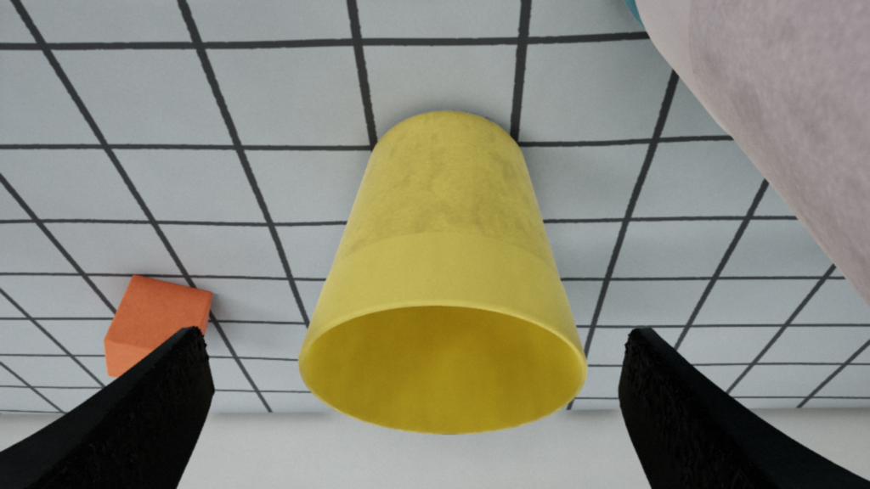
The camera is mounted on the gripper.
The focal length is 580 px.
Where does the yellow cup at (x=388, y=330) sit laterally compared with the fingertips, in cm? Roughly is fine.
Left 1cm.
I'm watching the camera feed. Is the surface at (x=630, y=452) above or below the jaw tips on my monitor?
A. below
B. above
A
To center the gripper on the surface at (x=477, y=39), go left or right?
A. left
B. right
B
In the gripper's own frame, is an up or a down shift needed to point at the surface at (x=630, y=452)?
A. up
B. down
B
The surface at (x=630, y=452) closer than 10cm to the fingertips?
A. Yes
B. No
B
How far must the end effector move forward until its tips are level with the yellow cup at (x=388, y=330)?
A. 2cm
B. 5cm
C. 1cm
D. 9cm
B
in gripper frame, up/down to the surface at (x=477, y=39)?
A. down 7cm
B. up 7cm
B
